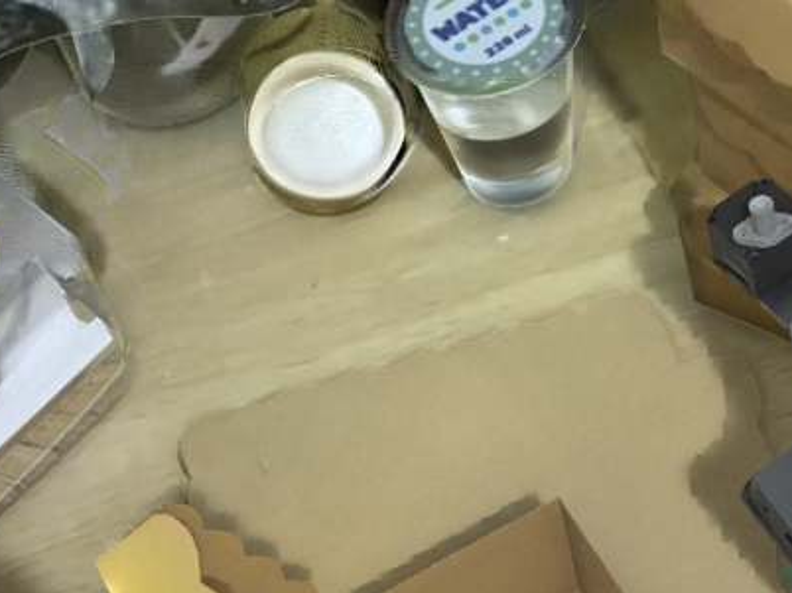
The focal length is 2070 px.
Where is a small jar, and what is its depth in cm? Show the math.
Location: (276, 44)
Edges: (240, 67), (372, 29)
Apparent size = √((372 − 240)² + (67 − 29)²) = 137 px
True size ≈ 5.9 cm
Depth = focal length × true size / apparent size = 2070 × 5.9 / 137 = 89.1 cm
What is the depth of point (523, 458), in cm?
79.5
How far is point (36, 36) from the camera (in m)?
0.738
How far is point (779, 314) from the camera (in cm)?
64.3
